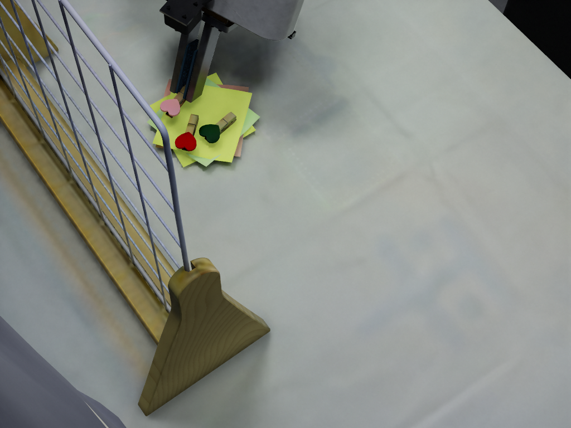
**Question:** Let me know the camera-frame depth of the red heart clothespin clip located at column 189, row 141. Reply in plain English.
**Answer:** It's roughly 89.7 cm from the lens.

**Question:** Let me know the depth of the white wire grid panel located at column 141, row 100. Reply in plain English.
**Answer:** It's roughly 49.7 cm from the lens.

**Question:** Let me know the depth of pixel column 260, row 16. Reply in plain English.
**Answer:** It's roughly 80.7 cm from the lens.

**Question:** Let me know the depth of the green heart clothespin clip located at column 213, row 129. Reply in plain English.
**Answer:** It's roughly 90.4 cm from the lens.

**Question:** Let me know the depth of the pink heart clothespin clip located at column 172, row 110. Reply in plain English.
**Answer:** It's roughly 89.7 cm from the lens.

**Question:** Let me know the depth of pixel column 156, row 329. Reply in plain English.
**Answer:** It's roughly 81.5 cm from the lens.

